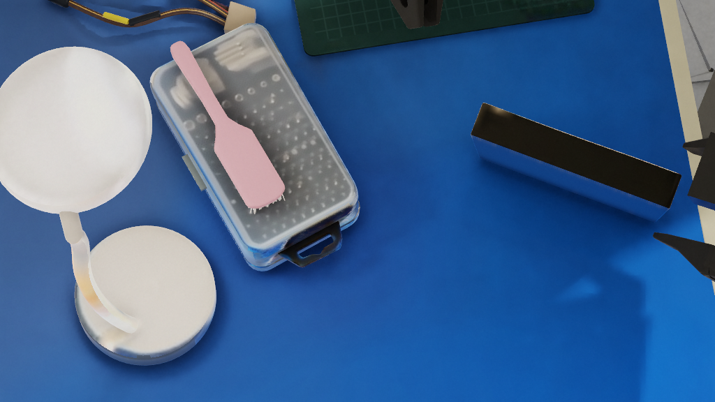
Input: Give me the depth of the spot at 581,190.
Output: I'd say 1.46 meters.
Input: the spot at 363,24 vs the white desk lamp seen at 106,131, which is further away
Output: Farther: the spot at 363,24
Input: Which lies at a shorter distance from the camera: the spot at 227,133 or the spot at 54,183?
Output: I'd say the spot at 54,183.
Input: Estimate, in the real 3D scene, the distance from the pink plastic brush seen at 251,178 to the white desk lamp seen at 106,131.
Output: I get 0.19 meters.
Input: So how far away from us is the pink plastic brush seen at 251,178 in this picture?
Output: Looks like 1.42 meters.
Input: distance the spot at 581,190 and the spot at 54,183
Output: Estimated: 0.40 meters.
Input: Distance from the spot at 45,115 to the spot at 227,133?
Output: Around 0.20 meters, point to point.
